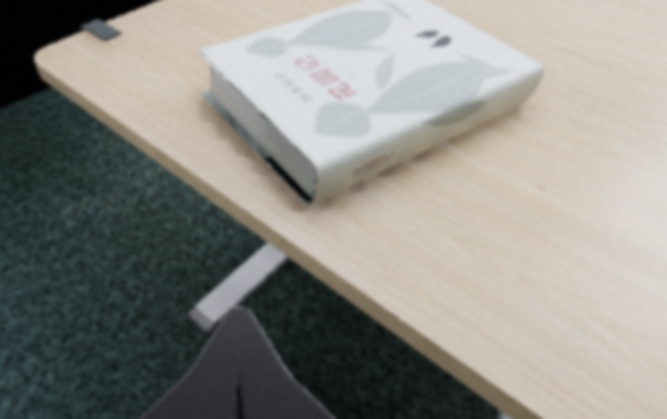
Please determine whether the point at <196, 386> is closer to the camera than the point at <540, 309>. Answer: yep
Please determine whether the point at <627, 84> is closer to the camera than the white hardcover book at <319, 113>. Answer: nope
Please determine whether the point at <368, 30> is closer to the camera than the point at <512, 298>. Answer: nope
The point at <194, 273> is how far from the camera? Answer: roughly 97.1 cm
